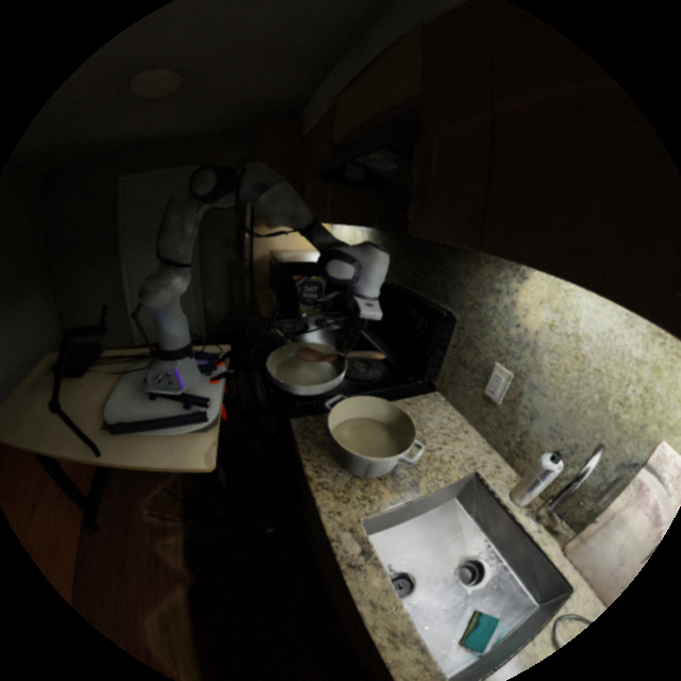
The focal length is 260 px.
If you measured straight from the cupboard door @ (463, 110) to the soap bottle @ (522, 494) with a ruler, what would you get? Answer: Around 95.9 centimeters.
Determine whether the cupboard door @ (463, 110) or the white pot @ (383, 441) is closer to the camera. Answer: The cupboard door is closer.
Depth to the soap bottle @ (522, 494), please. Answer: 49.4 centimeters, roughly.
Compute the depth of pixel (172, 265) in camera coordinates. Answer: Roughly 64.0 centimeters.
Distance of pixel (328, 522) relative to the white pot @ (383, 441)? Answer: That's roughly 30.2 centimeters.
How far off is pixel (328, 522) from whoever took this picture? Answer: I'd say 49.9 centimeters.
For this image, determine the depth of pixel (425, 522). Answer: It's roughly 63.0 centimeters from the lens.
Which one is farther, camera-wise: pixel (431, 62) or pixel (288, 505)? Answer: Pixel (288, 505) lies farther out.
